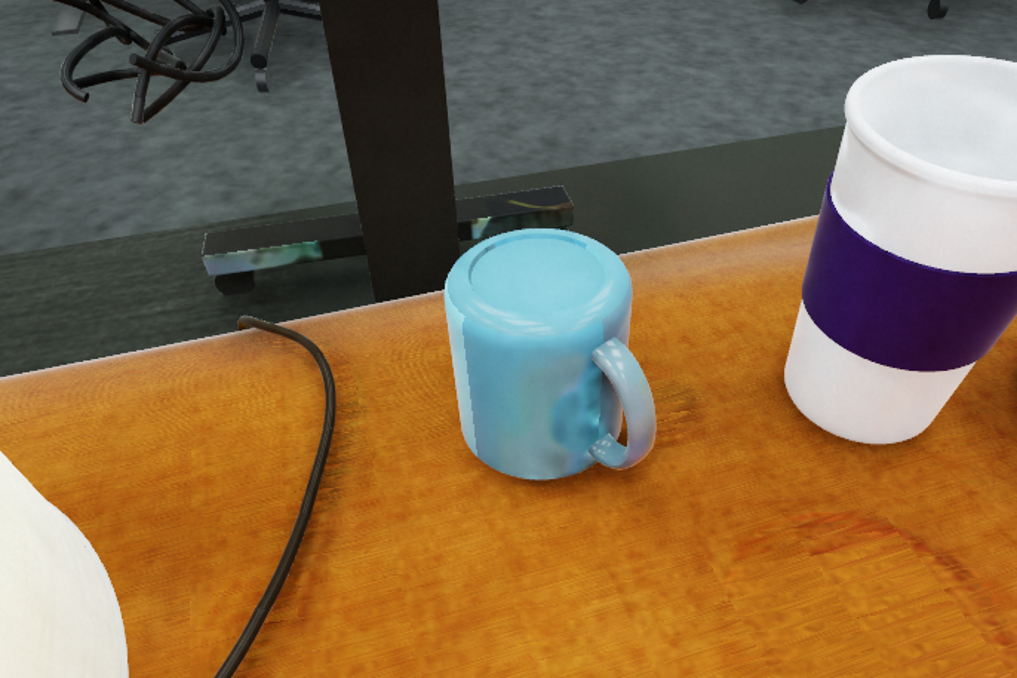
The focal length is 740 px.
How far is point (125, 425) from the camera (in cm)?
38.2
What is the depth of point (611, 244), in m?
1.300
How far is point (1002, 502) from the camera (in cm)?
32.9
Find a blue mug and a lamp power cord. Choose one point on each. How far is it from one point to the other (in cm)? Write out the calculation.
Blue mug: pixel (518, 404), depth ≈ 30.7 cm
Lamp power cord: pixel (297, 533), depth ≈ 31.6 cm
Difference in the image plane ≈ 10.9 cm
Depth difference = 31.6 − 30.7 = 0.9 cm
Distance = √(difference in the image plane² + depth difference²) = √(10.9² + 0.9²) = 10.9 cm
